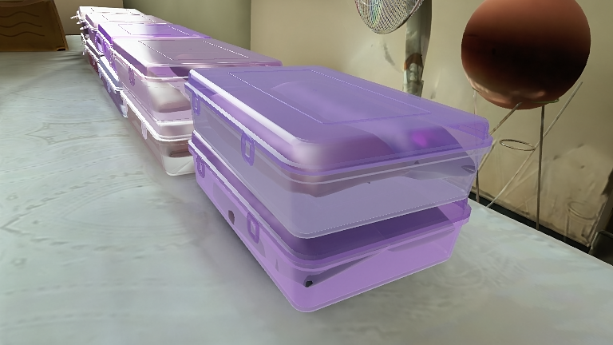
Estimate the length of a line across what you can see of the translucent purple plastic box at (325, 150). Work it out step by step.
Real size ~ 12.7 cm
Edges: (217, 153), (490, 147)
Size in pixels = sqrt((490 - 217)**2 + (153 - 147)**2) = 273 px
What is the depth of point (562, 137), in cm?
131.4
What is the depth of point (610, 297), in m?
0.192
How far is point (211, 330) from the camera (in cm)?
15.7
